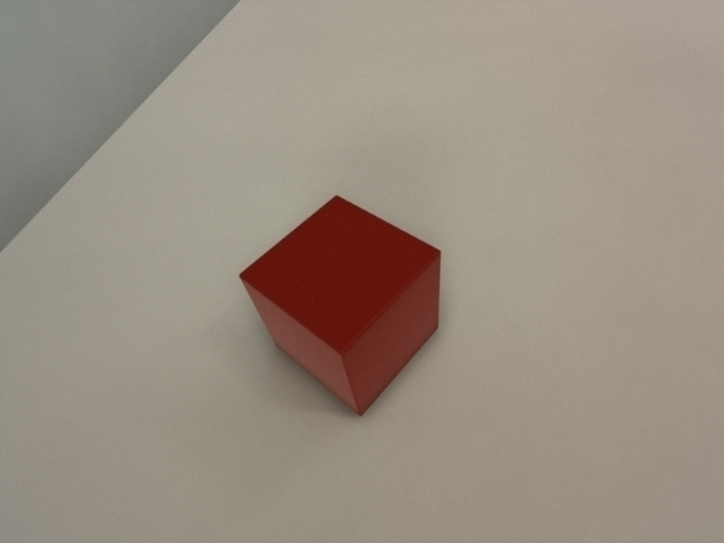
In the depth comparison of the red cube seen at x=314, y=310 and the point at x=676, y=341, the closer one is the red cube seen at x=314, y=310.
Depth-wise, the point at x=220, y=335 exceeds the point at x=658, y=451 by 45mm.
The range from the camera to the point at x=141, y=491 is 153mm.
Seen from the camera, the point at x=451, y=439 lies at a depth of 153mm.
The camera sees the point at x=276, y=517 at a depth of 143mm.
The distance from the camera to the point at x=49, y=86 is 260mm.
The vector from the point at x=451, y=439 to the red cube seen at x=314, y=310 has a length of 66mm.
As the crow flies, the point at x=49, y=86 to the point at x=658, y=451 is 340mm.
